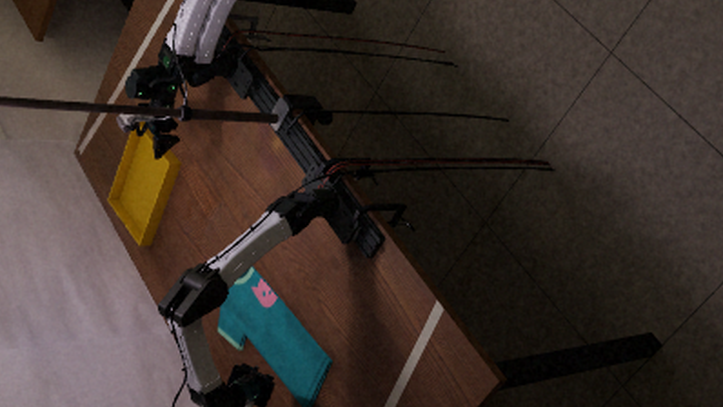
**camera to the spot at pixel (313,82) distance pls
Answer in m.**
3.45 m

**Distance of the spot at pixel (656,286) from the lens (m)?**
2.54 m

**I want to know how far the spot at pixel (545,93) is from the spot at pixel (654,126). Answer in m.**
0.34 m

**Looking at this photo, what's the depth of the spot at pixel (280,300) (m)?**
2.42 m

**How far off is the spot at pixel (654,126) from whoever took this picture (m)?**
2.53 m

**Distance of the spot at pixel (224,297) from the lens (m)?**
2.02 m

**i need the depth for the spot at pixel (238,99)
Answer in m.**
2.53 m

